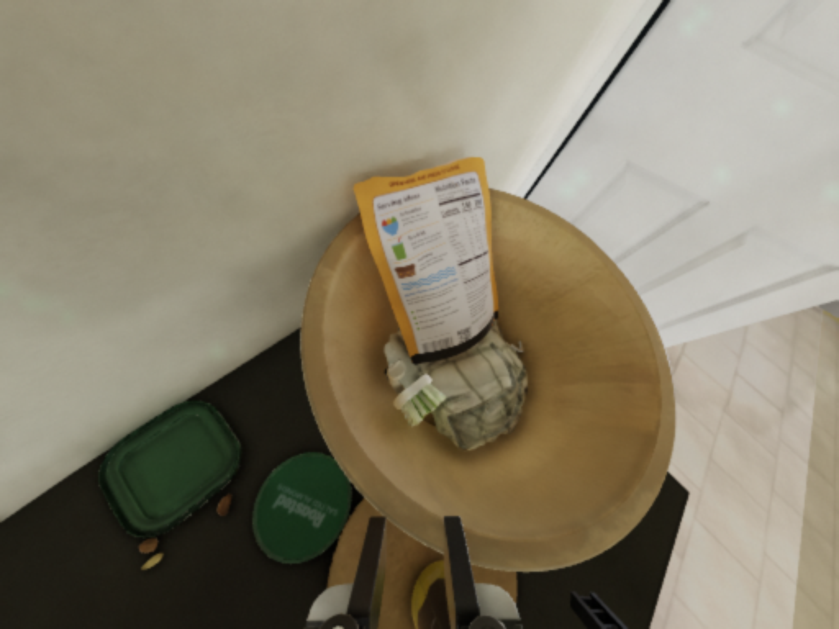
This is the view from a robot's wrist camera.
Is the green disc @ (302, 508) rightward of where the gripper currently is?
No.

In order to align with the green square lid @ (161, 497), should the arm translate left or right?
Left.

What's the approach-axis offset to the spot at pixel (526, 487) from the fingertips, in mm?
101 mm.

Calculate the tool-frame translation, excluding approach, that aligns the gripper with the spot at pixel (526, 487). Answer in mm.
Right: 90 mm, down: 49 mm.

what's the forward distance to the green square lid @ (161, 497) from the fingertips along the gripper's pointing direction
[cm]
12.1 cm.

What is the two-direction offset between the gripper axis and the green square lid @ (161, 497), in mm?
Left: 230 mm, down: 72 mm.

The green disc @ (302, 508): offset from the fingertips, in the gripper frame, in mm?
Left: 111 mm, down: 95 mm, forward: 136 mm.

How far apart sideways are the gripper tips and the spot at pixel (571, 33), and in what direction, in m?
Right: 0.151 m.

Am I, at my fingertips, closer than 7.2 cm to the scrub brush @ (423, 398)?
No.

